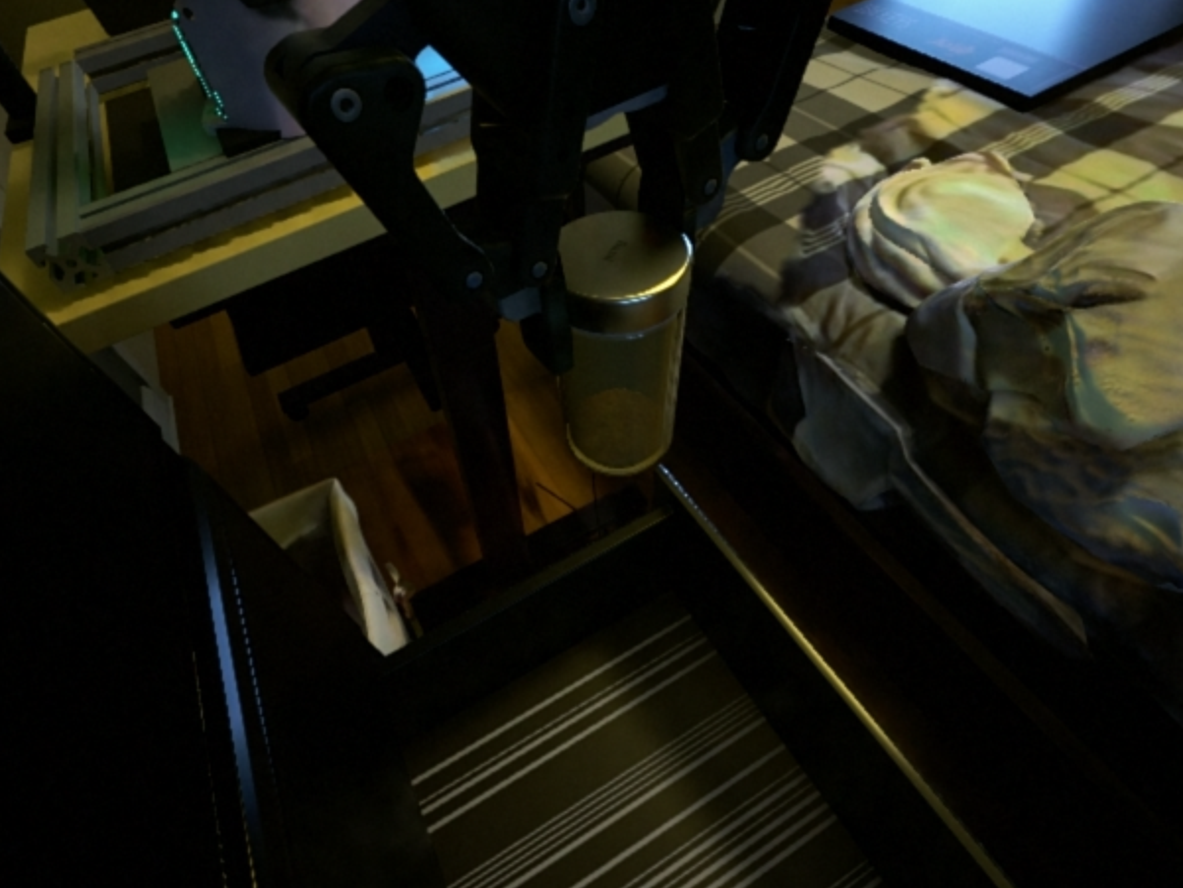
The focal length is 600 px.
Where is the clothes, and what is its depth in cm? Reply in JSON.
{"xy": [1107, 377], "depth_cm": 47.1}
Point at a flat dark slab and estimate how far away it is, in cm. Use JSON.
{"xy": [1056, 22], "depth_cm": 106.0}
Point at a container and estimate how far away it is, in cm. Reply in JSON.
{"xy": [634, 420], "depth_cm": 20.4}
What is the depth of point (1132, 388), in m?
0.465
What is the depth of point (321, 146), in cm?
11.0
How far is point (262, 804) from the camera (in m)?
0.178
